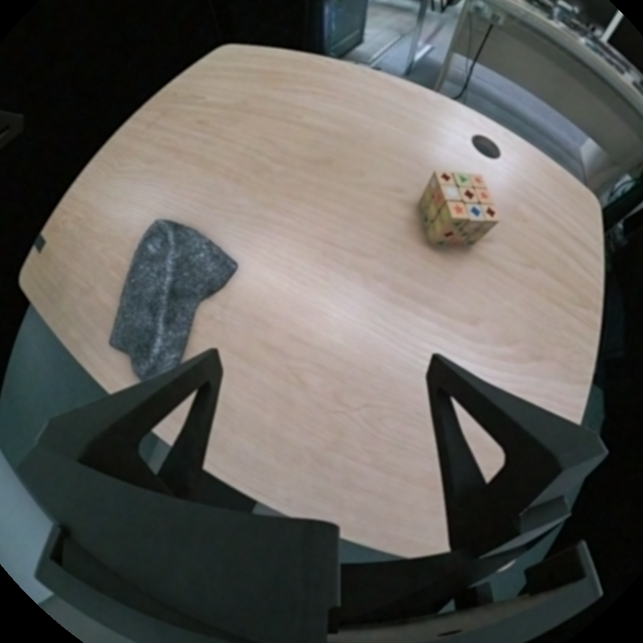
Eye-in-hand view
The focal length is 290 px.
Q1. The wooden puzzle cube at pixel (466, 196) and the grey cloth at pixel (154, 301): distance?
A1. 12.1 in.

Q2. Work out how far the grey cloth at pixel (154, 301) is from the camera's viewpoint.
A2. 9.4 in.

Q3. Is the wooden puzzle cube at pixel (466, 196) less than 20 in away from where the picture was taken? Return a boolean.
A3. True

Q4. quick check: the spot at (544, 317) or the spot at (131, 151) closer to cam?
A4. The spot at (544, 317).

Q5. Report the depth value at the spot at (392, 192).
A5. 11.4 in.

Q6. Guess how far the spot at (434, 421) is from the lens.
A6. 4.1 in.

